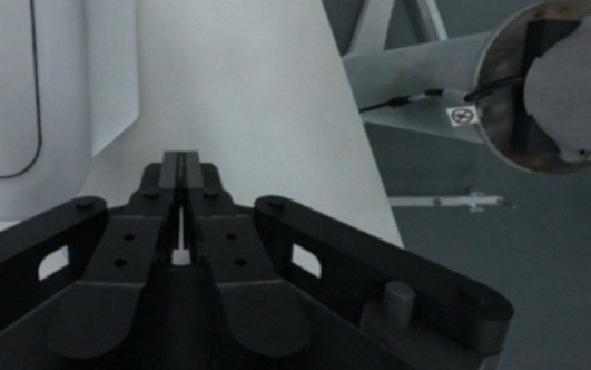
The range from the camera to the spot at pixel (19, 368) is 0.057 metres.
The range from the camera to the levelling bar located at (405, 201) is 1.342 metres.
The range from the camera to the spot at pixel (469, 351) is 0.088 metres.
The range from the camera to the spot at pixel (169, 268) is 0.086 metres.
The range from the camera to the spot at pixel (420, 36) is 1.348 metres.
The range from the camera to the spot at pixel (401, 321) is 0.090 metres.
